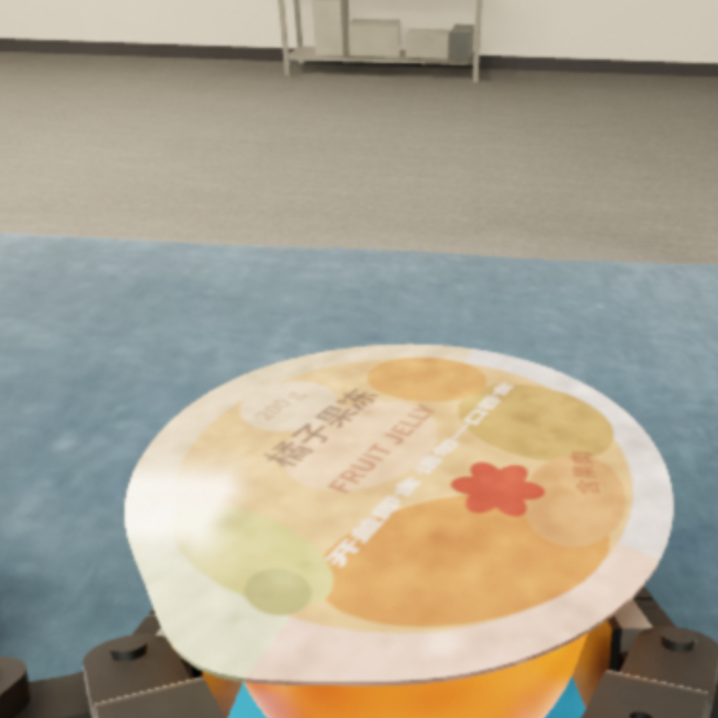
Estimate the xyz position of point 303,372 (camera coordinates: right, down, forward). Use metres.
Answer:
(-0.011, 0.003, 0.155)

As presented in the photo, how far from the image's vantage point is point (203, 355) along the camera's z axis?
0.471 meters

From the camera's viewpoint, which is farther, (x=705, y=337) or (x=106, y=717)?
(x=705, y=337)

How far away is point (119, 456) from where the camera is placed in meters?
0.382

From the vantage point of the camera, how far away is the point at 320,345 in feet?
1.565

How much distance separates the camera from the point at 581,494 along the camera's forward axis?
0.115m

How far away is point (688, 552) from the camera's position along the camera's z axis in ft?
0.989

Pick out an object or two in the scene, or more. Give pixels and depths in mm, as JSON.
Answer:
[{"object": "orange cup", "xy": [326, 592], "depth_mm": 99}]

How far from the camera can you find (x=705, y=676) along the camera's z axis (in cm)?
9.0

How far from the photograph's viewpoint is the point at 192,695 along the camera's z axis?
83mm

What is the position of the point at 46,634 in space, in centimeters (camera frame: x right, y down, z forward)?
(-11.8, 10.5, 28.3)

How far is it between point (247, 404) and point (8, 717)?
0.066 meters

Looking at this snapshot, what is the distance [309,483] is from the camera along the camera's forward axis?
0.121 m

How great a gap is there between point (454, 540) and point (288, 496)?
0.093 feet

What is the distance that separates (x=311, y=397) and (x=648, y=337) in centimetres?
38.2

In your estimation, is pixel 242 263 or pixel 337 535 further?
pixel 242 263

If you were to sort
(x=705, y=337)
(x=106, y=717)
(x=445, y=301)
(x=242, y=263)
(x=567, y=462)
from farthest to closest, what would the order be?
(x=242, y=263) → (x=445, y=301) → (x=705, y=337) → (x=567, y=462) → (x=106, y=717)
